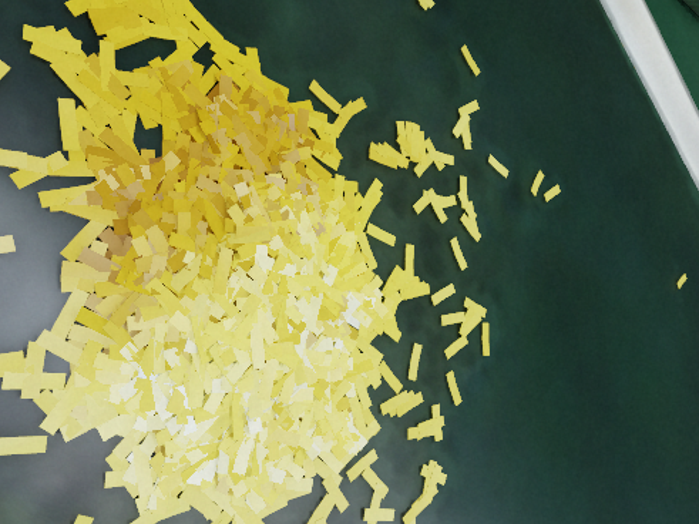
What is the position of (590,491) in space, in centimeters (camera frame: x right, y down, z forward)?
(12.1, 11.6, 28.4)

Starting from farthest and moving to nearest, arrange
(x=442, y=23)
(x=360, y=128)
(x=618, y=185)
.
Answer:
1. (x=618, y=185)
2. (x=442, y=23)
3. (x=360, y=128)

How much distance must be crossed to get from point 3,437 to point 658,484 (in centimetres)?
33.7

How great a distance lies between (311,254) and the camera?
187mm

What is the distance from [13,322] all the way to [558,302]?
0.781 feet

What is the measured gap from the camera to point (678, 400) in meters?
0.35

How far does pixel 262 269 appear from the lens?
0.569ft

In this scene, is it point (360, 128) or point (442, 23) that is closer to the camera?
point (360, 128)

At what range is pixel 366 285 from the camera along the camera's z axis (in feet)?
0.67

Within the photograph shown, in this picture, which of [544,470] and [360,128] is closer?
[360,128]

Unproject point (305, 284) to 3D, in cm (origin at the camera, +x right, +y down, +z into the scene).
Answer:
(-1.5, 0.7, 18.2)

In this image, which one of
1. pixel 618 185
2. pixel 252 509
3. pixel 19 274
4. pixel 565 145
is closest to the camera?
pixel 19 274

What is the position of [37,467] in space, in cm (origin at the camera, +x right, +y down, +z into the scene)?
(-7.9, 5.2, 13.7)

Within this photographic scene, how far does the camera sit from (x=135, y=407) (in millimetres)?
151

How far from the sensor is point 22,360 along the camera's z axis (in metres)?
0.14

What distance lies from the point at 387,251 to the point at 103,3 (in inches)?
4.89

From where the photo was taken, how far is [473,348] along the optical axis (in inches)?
9.48

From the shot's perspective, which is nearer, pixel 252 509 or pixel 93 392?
pixel 93 392

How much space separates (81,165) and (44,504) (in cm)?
8.8

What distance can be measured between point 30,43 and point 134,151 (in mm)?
37

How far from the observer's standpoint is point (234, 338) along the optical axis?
165 mm

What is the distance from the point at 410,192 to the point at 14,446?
0.521ft

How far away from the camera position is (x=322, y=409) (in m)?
0.19
